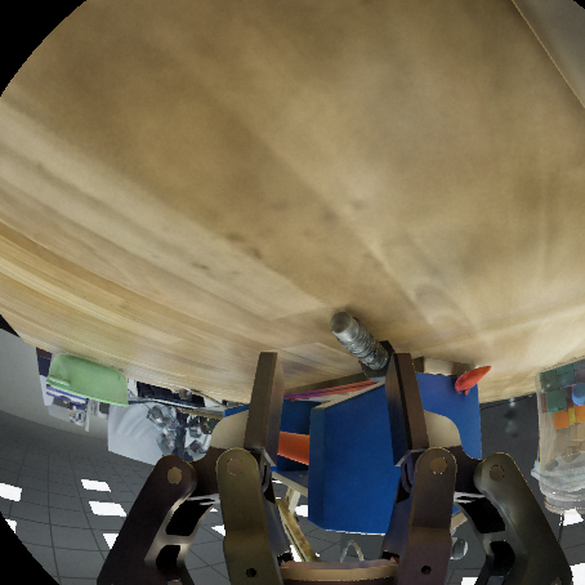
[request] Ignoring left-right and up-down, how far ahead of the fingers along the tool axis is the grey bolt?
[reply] Roughly 0.8 cm.
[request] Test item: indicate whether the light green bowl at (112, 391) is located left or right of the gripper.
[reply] The answer is left.
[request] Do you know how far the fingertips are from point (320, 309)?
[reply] About 2.5 cm straight-line.
